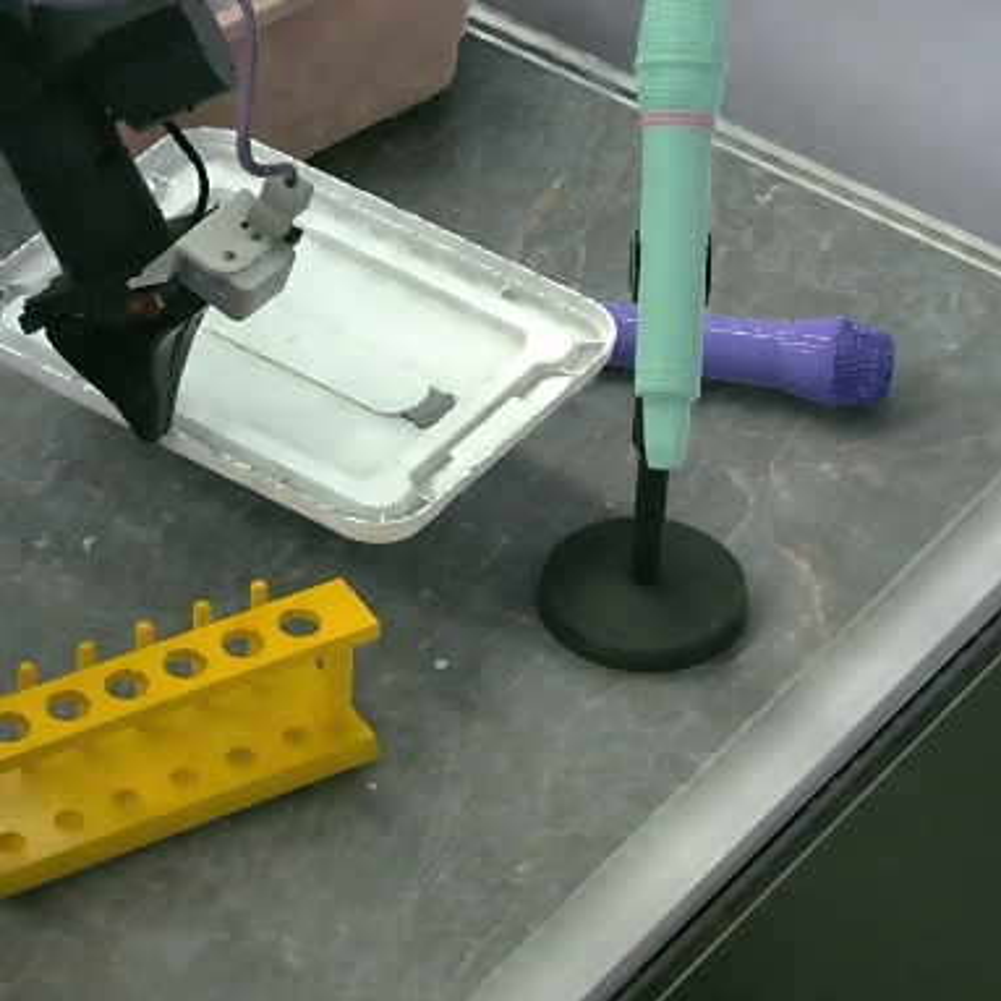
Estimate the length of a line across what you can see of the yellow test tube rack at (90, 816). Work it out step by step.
Actual size ≈ 10.5 cm
Opposite edges: (138, 623), (211, 820)
Size in the image = √((211 − 138)² + (820 − 623)²) = 210 px
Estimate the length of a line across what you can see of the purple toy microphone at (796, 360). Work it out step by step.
Actual size ≈ 3.9 cm
Opposite edges: (796, 394), (798, 321)
Size in the image = √((798 − 796)² + (394 − 321)²) = 73 px
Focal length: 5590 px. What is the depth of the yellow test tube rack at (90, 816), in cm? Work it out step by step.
Distance from the camera = focal length × actual size / size in the image = 5590 × 10.5 / 210 = 279.5 cm
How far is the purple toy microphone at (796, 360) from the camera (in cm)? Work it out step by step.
Distance from the camera = focal length × actual size / size in the image = 5590 × 3.9 / 73 = 298.6 cm
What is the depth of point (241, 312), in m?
2.708
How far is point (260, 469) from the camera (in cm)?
284.7
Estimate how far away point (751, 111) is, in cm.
331.5
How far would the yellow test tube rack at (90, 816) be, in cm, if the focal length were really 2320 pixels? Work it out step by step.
Distance from the camera = focal length × actual size / size in the image = 2320 × 10.5 / 210 = 116.0 cm
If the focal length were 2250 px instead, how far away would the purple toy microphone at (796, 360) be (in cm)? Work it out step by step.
Distance from the camera = focal length × actual size / size in the image = 2250 × 3.9 / 73 = 120.2 cm
